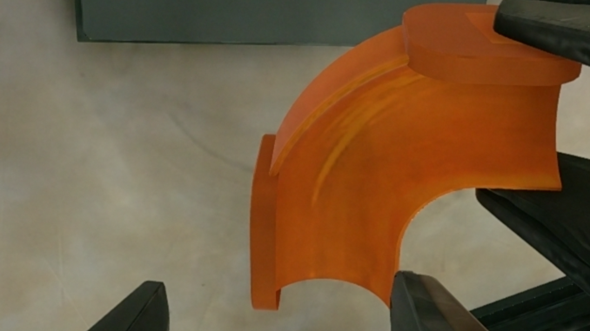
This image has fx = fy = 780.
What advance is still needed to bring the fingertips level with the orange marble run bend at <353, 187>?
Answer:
3.2 cm
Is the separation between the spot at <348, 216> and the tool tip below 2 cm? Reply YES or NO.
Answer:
NO
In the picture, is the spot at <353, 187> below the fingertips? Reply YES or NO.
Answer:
NO
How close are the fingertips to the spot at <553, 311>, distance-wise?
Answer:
23.8 cm
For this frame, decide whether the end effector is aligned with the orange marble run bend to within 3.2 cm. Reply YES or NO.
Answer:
YES
